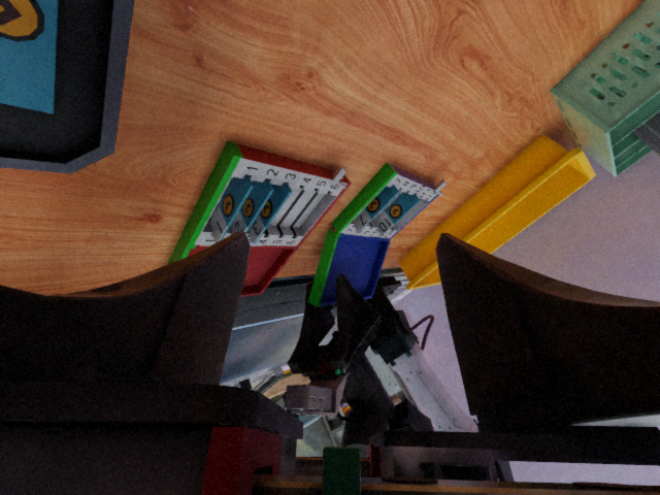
farther one between the green divided basket located at column 613, row 139 and the thin blue plate located at column 228, row 212: green divided basket
pixel column 396, row 74 vs the yellow bin located at column 537, row 168 closest: pixel column 396, row 74
z offset pixel column 402, row 235 from pixel column 328, row 285 (metres): 0.124
